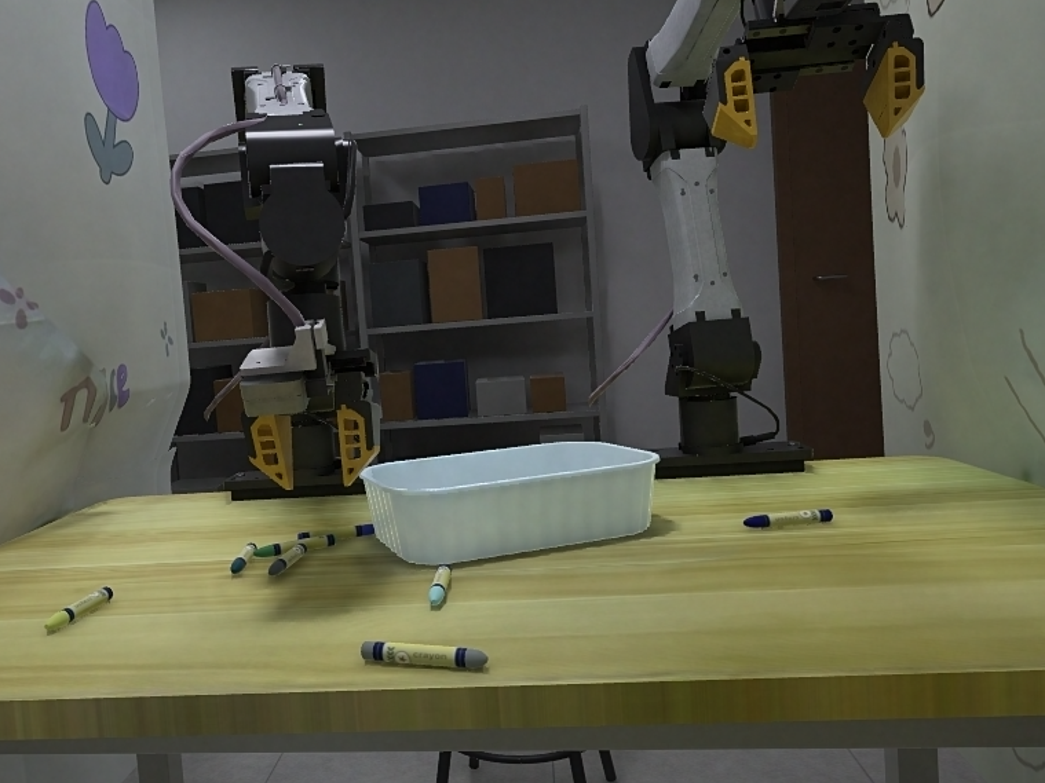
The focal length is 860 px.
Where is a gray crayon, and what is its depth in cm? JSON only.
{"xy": [446, 654], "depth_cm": 46.3}
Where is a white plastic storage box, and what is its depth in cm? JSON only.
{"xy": [508, 509], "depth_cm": 67.5}
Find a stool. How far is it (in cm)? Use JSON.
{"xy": [577, 771], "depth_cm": 146.8}
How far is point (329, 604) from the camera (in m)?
0.593
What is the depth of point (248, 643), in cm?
52.9
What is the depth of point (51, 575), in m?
0.732
